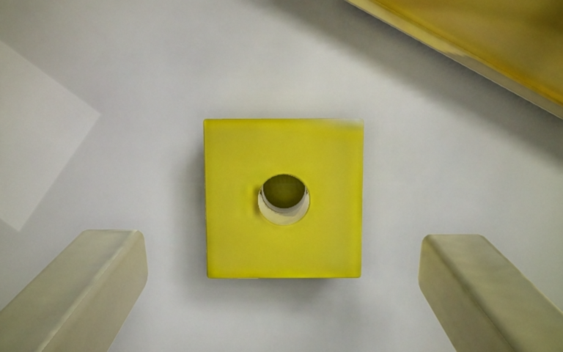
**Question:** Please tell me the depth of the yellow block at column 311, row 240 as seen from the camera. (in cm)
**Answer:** Somewhere near 13.6 cm.

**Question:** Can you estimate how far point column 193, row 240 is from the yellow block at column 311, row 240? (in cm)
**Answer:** 5.4 cm or so.

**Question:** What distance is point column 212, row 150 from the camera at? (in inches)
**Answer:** 5.2 in or so.

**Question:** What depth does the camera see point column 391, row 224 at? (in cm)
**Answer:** Somewhere near 16.6 cm.

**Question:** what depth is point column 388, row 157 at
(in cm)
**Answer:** Somewhere near 16.3 cm.

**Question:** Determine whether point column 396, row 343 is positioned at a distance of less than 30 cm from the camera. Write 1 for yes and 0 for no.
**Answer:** 1

